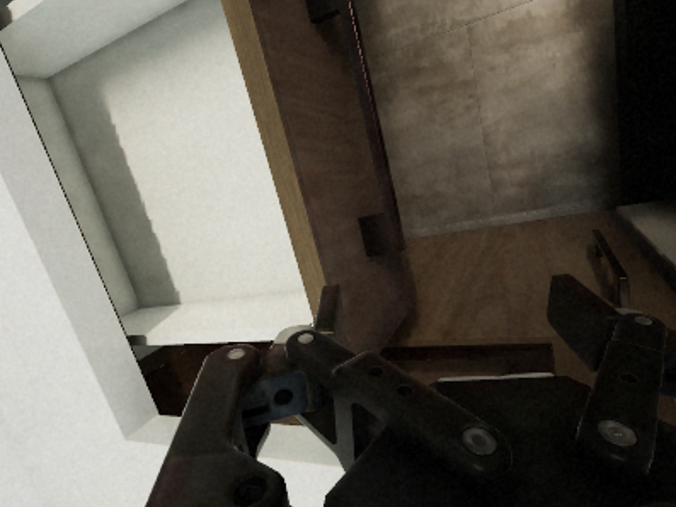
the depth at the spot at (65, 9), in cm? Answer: 36.6 cm.
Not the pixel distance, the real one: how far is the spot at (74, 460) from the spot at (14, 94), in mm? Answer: 361 mm.
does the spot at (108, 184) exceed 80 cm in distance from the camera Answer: No.
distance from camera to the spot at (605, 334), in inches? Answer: 4.5 in.
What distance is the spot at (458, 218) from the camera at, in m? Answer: 1.018 m.
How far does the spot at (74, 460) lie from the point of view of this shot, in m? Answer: 0.436 m.
